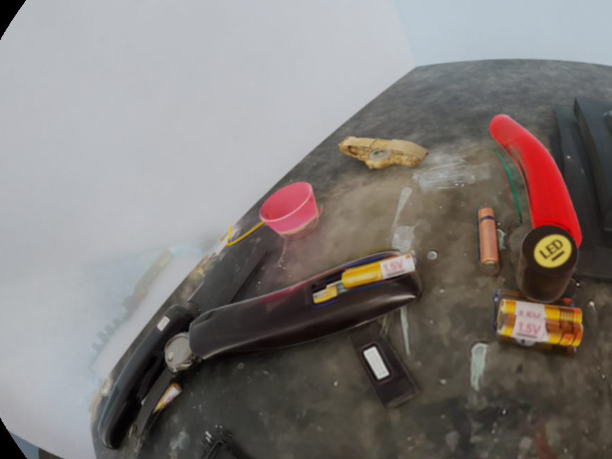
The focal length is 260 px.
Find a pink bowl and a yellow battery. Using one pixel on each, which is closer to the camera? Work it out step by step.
Pink bowl: at (285, 209), depth ~ 27.7 cm
Yellow battery: at (380, 270), depth ~ 14.5 cm
Comparison: 14.5 < 27.7
Answer: yellow battery
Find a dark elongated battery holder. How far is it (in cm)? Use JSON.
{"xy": [327, 305], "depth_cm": 15.1}
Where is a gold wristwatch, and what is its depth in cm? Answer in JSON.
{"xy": [386, 156], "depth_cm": 28.4}
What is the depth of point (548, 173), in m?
0.123
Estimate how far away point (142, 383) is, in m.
0.160
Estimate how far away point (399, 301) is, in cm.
14.5
